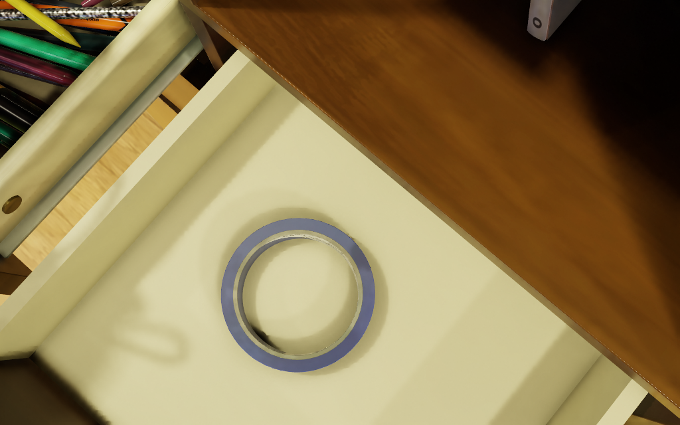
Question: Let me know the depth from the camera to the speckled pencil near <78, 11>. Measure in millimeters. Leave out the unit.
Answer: 463

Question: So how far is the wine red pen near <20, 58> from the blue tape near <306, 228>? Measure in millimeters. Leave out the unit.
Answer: 225

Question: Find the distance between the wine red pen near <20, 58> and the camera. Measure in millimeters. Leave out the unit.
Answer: 468

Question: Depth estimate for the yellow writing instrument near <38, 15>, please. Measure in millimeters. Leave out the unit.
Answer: 455

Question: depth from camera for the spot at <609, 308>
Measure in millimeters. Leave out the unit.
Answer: 336

